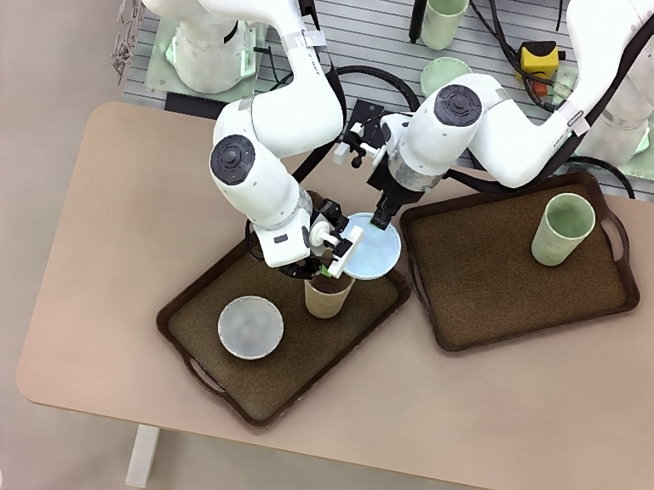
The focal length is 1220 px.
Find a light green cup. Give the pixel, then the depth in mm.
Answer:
(577, 216), 2180 mm

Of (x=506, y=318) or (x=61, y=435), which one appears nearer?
(x=506, y=318)

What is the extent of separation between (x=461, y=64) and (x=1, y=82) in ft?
4.674

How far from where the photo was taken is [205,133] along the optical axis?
2.317 m

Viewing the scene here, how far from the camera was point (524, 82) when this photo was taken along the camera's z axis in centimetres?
250.8

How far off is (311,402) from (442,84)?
0.789m

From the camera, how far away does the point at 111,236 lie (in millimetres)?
2228

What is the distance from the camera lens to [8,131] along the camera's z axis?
10.765ft

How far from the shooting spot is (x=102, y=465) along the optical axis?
2.968m

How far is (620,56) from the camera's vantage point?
1.782m

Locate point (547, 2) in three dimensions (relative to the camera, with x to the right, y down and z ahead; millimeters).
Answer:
(477, -527, 2639)

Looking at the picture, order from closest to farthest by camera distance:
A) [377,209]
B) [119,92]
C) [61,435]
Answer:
[377,209]
[61,435]
[119,92]

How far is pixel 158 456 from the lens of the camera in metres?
2.985

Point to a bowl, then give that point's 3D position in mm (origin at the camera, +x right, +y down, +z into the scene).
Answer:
(257, 328), at (-124, 149, 2171)

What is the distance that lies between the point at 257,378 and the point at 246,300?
138 mm

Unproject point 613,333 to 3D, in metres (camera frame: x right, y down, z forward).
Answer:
(0.522, 0.162, 2.219)

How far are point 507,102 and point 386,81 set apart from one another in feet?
2.570

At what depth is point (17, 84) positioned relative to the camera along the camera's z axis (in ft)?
10.940
